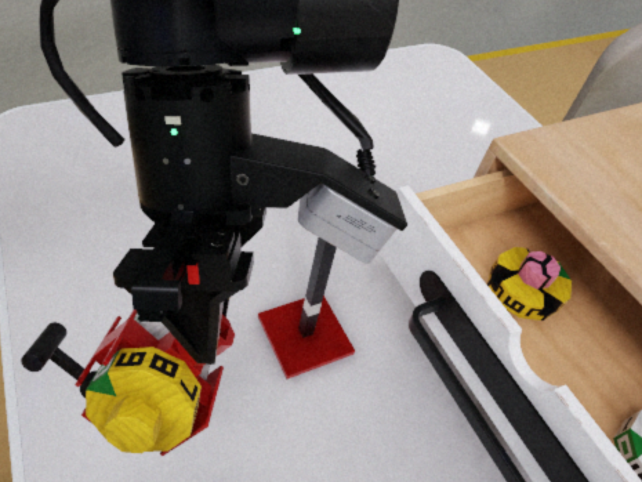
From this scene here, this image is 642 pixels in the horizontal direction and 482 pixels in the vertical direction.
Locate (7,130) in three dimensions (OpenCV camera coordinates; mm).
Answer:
(-426, -150, 669)

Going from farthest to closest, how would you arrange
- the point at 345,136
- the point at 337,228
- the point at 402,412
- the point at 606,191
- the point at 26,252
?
the point at 345,136 > the point at 26,252 > the point at 402,412 > the point at 606,191 > the point at 337,228

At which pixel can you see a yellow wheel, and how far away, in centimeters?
(140, 399), 27.1 centimeters

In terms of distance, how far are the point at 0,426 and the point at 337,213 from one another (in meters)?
1.228

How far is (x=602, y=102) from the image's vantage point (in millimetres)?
1078

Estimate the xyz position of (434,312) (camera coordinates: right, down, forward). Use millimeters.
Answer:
(89, 57, 417)

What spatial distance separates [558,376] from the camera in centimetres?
40.8

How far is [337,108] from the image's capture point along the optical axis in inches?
10.66

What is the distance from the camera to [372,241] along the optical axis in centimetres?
24.3

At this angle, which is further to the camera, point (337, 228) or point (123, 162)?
point (123, 162)

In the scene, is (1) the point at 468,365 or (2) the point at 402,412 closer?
(1) the point at 468,365

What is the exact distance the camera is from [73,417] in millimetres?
448

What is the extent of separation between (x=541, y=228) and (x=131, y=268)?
408mm

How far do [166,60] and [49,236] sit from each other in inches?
17.75

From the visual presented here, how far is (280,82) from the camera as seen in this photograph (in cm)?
82.6

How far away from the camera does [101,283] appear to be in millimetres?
540

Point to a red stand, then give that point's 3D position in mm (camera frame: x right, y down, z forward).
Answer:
[297,345], at (-24, 106, 520)

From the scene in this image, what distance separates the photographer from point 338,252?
617 millimetres

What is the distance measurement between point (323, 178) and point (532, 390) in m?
0.214
